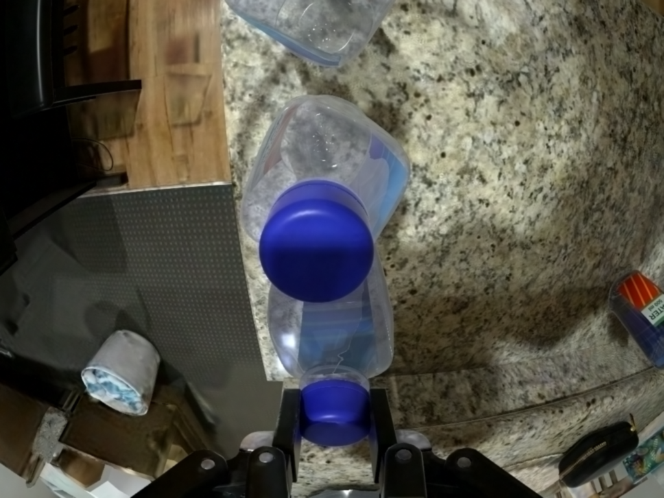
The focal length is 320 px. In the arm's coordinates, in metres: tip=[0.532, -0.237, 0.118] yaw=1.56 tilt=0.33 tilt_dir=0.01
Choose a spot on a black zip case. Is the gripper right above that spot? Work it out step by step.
Black zip case: at (597, 445)
Where the gripper would land: (332, 239)
Offset right in the picture ~ 0.363 m
Offset up in the picture ~ -0.241 m
Picture right, in the arm's axes = (cos(yaw), sin(yaw)) = (cos(1.56), sin(1.56)) = (0.011, 1.000)
Picture up, in the arm's axes = (-sin(yaw), cos(yaw)) = (-1.000, 0.011)
Move = offset right * picture right + offset up * picture up = 0.363 * (0.011, 1.000) + (-0.241) * (-1.000, 0.011) = (0.245, 0.360) m
Target = tip + move = (0.532, -0.237) + (0.245, 0.360) = (0.777, 0.123) m
Length of the move = sqrt(0.245**2 + 0.360**2) = 0.435 m
Lined up (within 0.02 m)? 0.435 >= 0.02, so no
